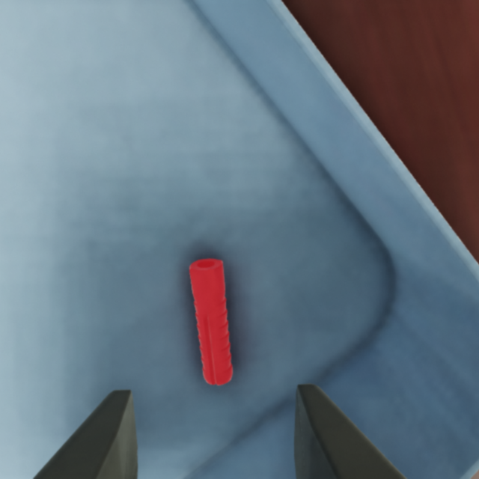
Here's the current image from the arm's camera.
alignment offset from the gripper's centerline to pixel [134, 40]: 13 mm to the left, then 47 mm up.
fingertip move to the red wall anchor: 2 mm to the left, then 5 mm up, then 31 mm forward.
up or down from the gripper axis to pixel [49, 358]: Down.
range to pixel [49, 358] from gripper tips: 48 mm.
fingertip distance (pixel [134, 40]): 65 mm.
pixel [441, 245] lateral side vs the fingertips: Right.
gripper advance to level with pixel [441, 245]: 8 mm.
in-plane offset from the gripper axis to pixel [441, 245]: 34 mm to the right, then 25 mm up.
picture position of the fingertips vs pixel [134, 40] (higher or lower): Lower.
